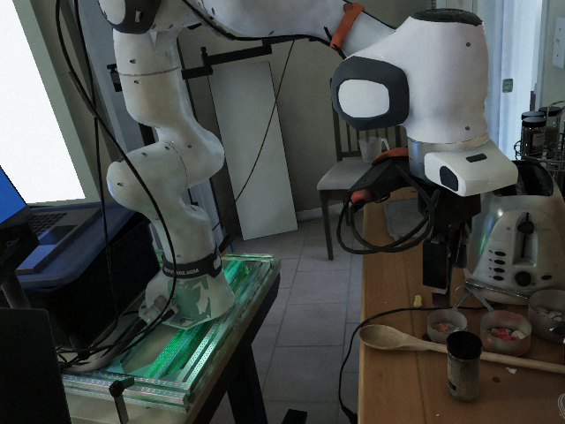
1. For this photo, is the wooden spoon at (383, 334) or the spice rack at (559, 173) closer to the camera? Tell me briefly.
The wooden spoon, I think.
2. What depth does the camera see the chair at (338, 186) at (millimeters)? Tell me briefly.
2500 mm or so.
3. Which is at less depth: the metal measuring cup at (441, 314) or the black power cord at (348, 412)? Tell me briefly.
The metal measuring cup, by the look of it.
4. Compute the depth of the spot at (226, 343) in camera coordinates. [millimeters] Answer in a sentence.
It's about 991 mm away.
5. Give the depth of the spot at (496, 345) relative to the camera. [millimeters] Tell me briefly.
Depth: 676 mm.
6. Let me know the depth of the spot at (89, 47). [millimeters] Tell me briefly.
About 1764 mm from the camera.
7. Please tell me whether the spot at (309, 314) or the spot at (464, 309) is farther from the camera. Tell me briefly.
The spot at (309, 314).
